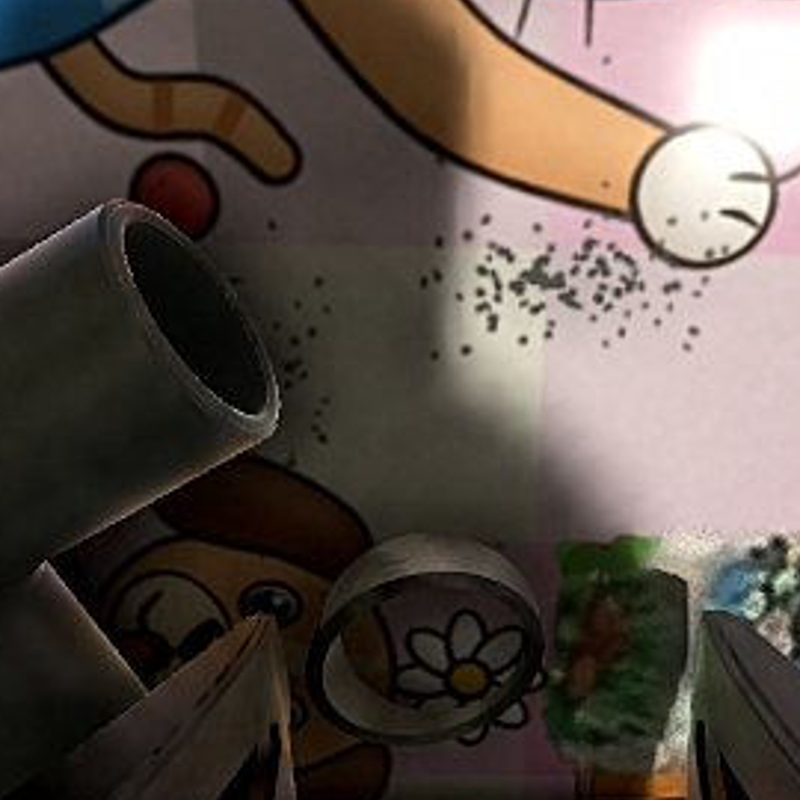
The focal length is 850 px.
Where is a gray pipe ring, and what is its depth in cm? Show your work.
Pixel: (365, 706)
Edge pixels: (314, 640), (545, 640)
Span in pixels = 545 - 314 = 231 px
Actual span ≈ 2.8 cm
Depth = focal length × actual span / span in pixels = 850 × 2.8 / 231 = 10.3 cm
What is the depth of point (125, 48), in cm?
8.8
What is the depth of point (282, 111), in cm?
9.0
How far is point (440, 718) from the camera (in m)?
0.11
